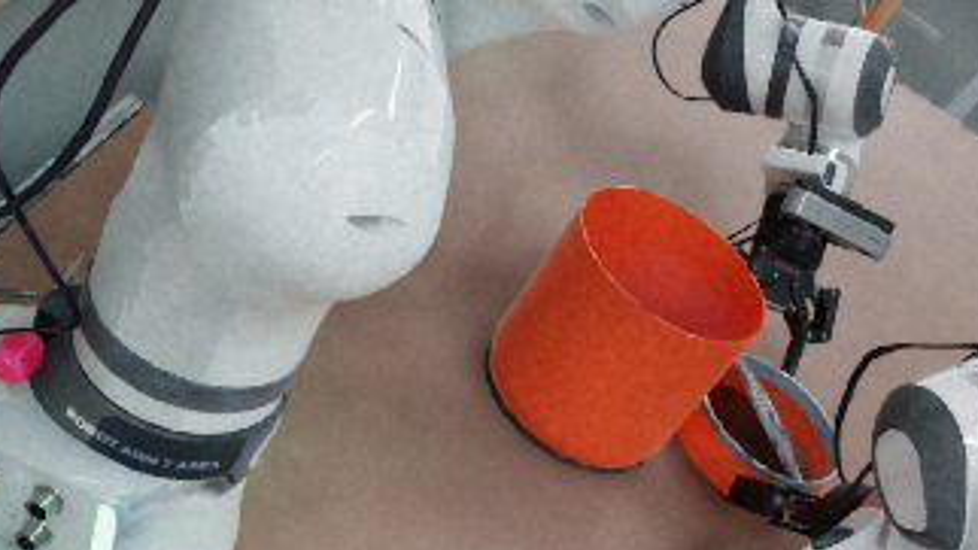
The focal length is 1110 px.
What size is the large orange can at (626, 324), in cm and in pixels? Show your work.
True size ≈ 24.8 cm
Edges: (536, 446), (704, 222)
Size in pixels = √((704 − 536)² + (446 − 222)²) = 280 px
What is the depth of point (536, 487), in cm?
91.5
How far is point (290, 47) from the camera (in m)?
0.376
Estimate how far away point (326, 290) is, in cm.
41.1
